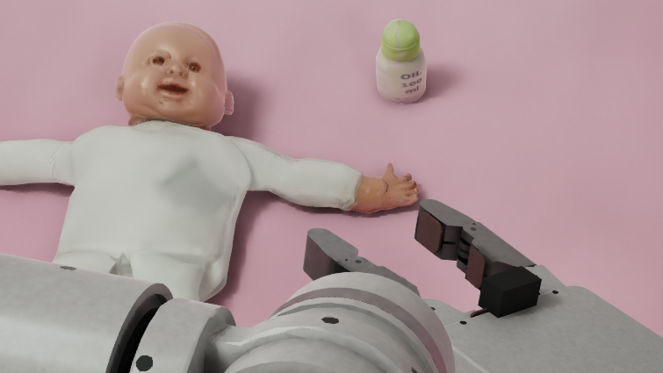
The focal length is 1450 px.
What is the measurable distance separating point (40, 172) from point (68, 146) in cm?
4.0

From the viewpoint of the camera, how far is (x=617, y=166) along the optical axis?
154.4 cm

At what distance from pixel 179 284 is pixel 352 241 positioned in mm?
201

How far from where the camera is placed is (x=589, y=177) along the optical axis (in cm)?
153.6

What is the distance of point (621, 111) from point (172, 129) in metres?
0.492

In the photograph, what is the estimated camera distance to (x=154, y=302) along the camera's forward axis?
28.66 inches

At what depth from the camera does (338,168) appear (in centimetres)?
150.8

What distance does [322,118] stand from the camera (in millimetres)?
1611

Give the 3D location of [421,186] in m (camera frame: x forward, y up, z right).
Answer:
(1.539, 0.000, 0.095)

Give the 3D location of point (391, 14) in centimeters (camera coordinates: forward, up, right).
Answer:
(171.5, 20.3, 7.0)

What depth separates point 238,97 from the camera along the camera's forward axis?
163.7cm

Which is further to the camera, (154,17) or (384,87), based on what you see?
(154,17)

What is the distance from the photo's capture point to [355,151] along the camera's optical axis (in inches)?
62.04

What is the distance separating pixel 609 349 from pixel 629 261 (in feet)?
1.387

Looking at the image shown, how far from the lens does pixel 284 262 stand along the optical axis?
1481 millimetres

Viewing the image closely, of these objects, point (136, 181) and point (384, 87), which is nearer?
point (136, 181)

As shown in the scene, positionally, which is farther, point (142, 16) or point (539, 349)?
point (142, 16)
